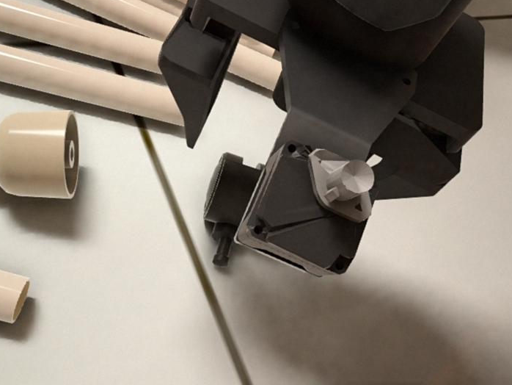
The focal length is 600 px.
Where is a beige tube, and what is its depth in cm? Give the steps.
Pixel: (53, 23)
Endpoints: (37, 41), (46, 8)
Apparent span = sqrt((46 - 37)^2 + (41 - 8)^2) = 34 px
Physical span ≈ 1.9 cm
Distance from the camera = focal length * physical span / apparent span = 600 * 1.9 / 34 = 33.5 cm
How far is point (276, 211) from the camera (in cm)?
13.7
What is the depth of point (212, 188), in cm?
30.0
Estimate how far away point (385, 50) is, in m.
0.188
